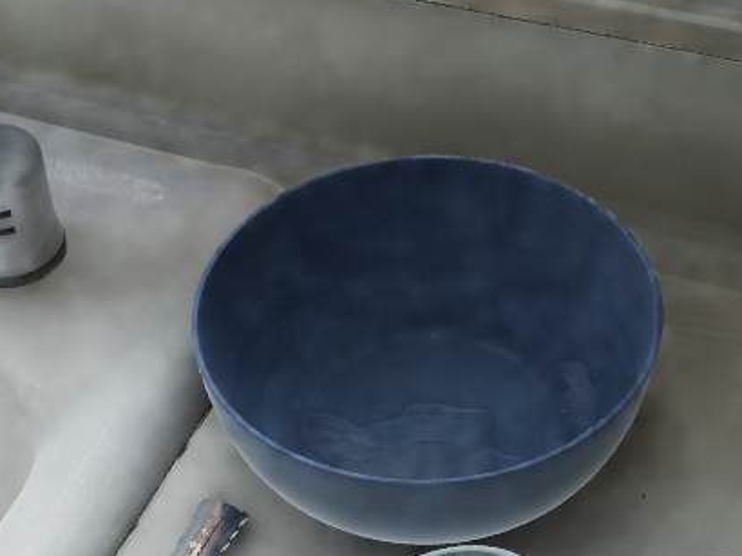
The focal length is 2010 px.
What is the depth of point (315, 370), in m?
0.793
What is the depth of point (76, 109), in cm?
92.7
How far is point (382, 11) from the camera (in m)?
0.813
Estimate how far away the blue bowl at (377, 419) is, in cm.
73.2
